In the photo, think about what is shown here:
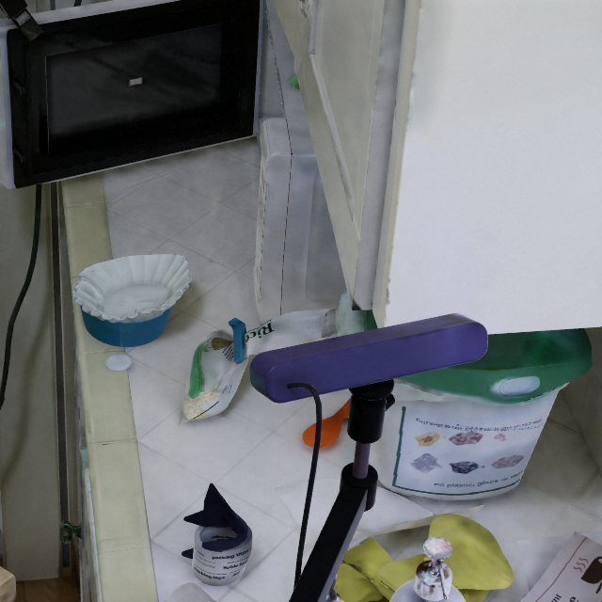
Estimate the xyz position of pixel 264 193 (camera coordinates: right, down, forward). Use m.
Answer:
(-0.042, -0.123, 1.897)

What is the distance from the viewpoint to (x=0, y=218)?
241.5 cm

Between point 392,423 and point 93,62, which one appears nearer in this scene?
point 392,423

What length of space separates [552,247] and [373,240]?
156mm

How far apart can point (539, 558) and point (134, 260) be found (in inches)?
24.48

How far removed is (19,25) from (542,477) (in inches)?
32.90

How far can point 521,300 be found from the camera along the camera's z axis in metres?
1.46

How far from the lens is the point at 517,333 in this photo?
167.3cm

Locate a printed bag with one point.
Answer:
[213, 372]

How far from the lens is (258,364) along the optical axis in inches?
45.04

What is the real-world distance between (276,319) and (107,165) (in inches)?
20.00

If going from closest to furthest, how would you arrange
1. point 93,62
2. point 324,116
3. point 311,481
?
point 311,481
point 324,116
point 93,62

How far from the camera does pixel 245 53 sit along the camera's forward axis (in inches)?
88.45

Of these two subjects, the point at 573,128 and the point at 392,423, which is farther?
the point at 392,423

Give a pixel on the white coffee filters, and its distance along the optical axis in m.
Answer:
[118, 291], 2.003 m

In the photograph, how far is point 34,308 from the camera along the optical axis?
252.4 centimetres

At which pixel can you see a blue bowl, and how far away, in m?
[145,334], 1.956 m

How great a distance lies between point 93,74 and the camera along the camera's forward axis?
7.127 ft

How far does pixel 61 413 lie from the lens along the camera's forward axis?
2690 mm

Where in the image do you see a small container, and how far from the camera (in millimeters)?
(221,562), 1661 millimeters

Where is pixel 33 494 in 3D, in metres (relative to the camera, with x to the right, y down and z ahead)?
(-0.446, 0.322, 2.756)
